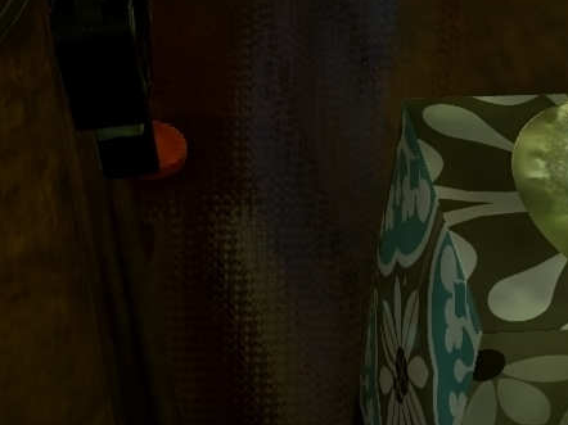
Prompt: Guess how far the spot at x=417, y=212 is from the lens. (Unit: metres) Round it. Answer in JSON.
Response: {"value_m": 0.66}

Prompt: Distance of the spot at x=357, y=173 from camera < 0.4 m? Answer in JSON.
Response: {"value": false}

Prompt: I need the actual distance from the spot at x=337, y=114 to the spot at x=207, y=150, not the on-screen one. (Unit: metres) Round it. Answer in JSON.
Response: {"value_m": 0.06}

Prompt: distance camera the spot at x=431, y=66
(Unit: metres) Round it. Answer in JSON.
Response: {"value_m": 0.92}

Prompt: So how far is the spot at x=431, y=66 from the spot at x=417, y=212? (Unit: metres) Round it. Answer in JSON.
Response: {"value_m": 0.26}

